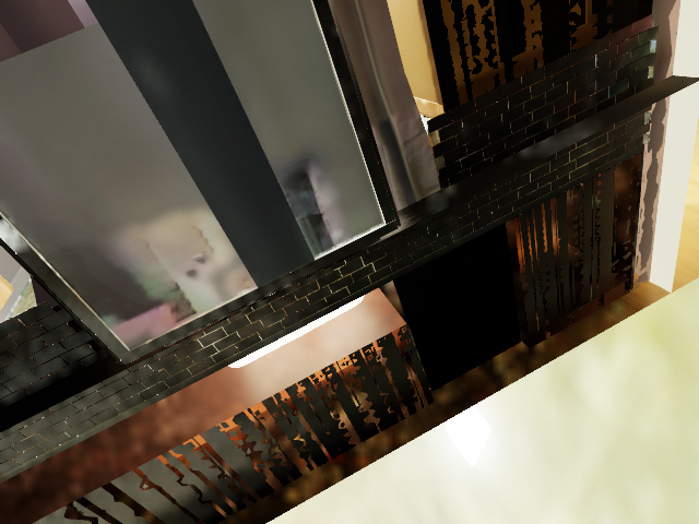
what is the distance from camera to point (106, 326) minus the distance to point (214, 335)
-30 centimetres

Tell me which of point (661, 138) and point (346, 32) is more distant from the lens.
point (661, 138)

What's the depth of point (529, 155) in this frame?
162 centimetres

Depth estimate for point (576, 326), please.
232 centimetres

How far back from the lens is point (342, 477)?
208 centimetres

